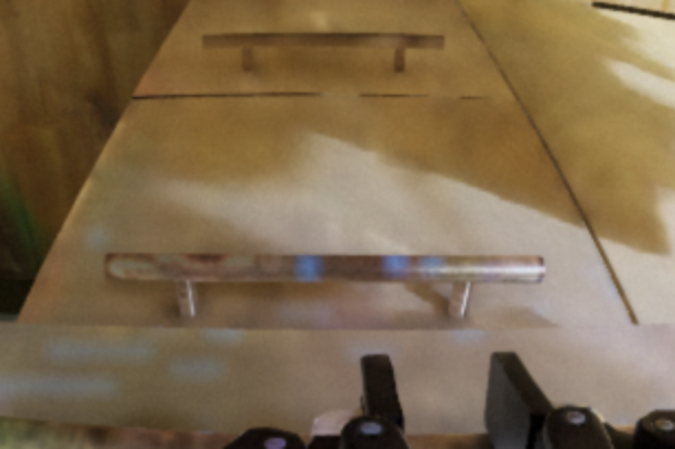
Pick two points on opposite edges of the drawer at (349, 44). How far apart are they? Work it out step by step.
Actual size ≈ 29.9 cm
Endpoints: (162, 44), (483, 44)
Size in pixels = 483 − 162 = 321 px
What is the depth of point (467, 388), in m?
0.211
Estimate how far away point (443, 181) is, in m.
0.382
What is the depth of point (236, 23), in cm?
62.4
